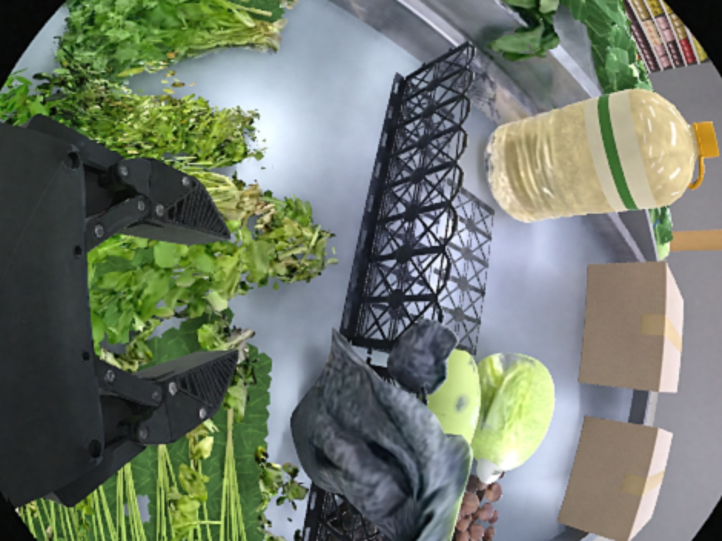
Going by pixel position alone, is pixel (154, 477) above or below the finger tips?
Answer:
In the image, pixel (154, 477) is below the finger tips.
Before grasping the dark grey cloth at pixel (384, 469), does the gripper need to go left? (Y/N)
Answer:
N
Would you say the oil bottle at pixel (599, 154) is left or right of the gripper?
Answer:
For the oil bottle at pixel (599, 154), it's right.
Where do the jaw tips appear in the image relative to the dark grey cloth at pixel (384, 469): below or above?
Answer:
In the image, the jaw tips are above the dark grey cloth at pixel (384, 469).
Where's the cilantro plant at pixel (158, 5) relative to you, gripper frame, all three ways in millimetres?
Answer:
97mm left, 256mm up and 25mm forward in the gripper frame.
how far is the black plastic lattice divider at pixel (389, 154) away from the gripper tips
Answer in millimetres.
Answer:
Around 306mm to the black plastic lattice divider at pixel (389, 154).
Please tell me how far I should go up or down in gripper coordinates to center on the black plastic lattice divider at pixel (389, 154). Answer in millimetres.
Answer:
For the arm to point straight at the black plastic lattice divider at pixel (389, 154), its up/down shift in the end effector's frame is 167mm up.
